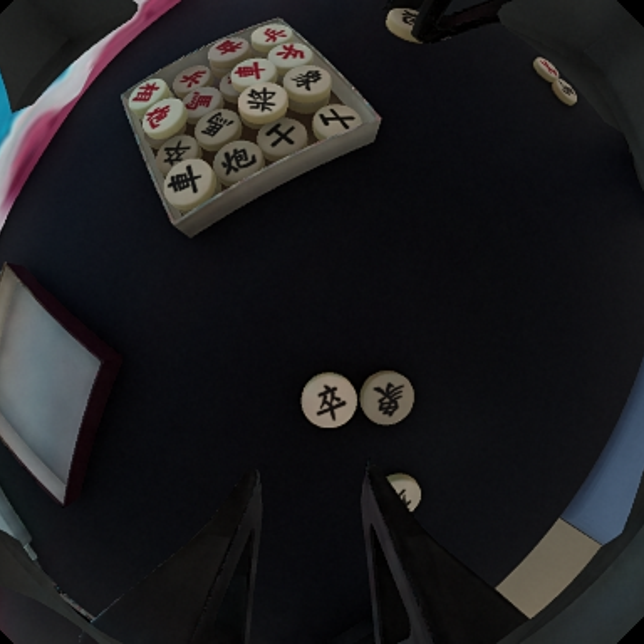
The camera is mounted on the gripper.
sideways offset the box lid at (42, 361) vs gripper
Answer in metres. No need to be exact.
0.18 metres left

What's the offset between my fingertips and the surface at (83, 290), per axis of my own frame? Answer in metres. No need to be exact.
0.14 metres left, 0.04 metres up, 0.08 metres forward

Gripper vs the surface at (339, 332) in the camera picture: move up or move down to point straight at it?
Up

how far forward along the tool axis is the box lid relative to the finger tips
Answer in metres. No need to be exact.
Approximately 0.06 metres

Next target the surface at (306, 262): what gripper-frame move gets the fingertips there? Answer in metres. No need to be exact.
0.00 metres left, 0.05 metres up, 0.09 metres forward

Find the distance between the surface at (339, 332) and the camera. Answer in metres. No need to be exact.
Approximately 0.15 metres

